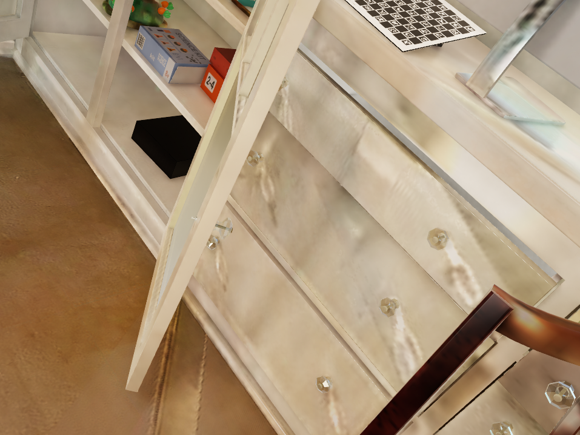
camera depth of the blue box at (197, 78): 5 feet
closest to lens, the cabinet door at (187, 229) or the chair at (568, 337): the chair
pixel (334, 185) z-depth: 4 feet
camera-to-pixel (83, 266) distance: 5 feet
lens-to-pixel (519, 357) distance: 3 feet
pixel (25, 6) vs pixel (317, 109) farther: pixel (25, 6)
